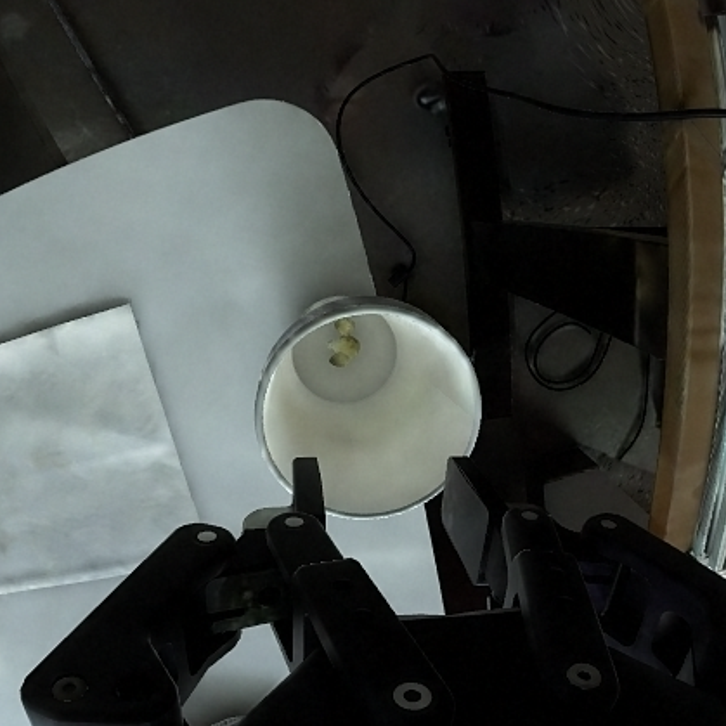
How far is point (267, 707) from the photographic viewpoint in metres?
0.071

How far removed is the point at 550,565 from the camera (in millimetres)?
99

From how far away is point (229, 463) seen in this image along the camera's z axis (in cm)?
35.9

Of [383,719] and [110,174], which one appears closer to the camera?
[383,719]

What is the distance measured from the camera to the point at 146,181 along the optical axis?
1.016 feet

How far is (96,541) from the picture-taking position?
0.358 meters

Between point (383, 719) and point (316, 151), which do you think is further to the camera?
point (316, 151)

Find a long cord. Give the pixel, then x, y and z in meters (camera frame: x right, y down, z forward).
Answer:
[636, 116], at (0.205, -0.187, 0.380)

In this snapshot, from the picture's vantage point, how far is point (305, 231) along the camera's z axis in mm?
330

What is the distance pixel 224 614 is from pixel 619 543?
3.40 inches

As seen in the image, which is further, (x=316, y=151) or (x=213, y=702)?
(x=213, y=702)

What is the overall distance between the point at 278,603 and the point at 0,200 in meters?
0.311

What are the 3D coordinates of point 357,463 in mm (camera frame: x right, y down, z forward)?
(-2, 47, 271)

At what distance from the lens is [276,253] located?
33.1 cm

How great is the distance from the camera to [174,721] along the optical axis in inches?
2.62

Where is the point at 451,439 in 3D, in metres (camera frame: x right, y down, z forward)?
(0.038, 0.032, 0.246)

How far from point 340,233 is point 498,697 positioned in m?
0.289

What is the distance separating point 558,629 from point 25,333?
1.129ft
